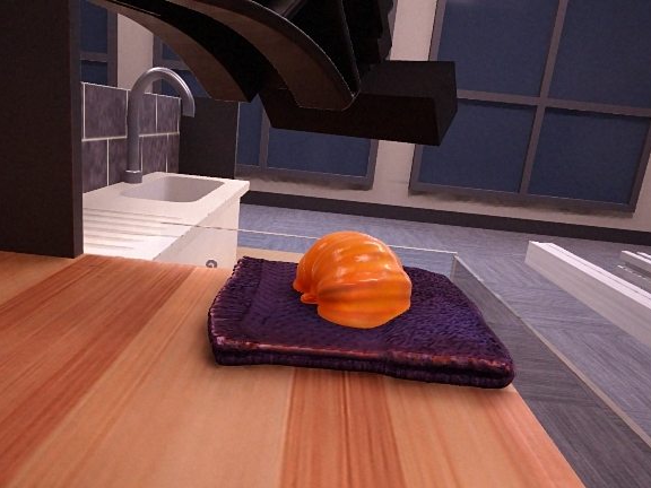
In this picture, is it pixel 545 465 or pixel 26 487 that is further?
pixel 545 465

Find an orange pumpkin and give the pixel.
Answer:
(350, 292)

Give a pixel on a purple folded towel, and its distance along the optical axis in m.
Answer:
(242,311), 0.185 m

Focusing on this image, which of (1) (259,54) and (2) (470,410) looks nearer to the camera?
(2) (470,410)

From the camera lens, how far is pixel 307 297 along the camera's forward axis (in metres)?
0.204

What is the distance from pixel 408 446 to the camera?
135mm

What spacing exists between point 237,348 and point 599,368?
1.575m

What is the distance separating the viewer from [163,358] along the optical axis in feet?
0.541

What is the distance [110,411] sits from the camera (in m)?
0.133

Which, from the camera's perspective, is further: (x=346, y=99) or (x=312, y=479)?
(x=346, y=99)

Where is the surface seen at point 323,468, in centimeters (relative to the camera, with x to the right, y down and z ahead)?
(-0.1, 5.7, 12.2)

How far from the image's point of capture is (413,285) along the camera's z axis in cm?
22.8

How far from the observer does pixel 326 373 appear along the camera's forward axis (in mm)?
169

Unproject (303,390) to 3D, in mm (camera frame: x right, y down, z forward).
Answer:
(-7, 47, 156)

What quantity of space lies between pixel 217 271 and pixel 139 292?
1.94 inches

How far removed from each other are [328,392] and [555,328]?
179.2 centimetres

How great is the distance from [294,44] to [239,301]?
0.101 m

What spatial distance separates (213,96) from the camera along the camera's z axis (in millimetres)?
190

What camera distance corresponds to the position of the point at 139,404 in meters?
0.138
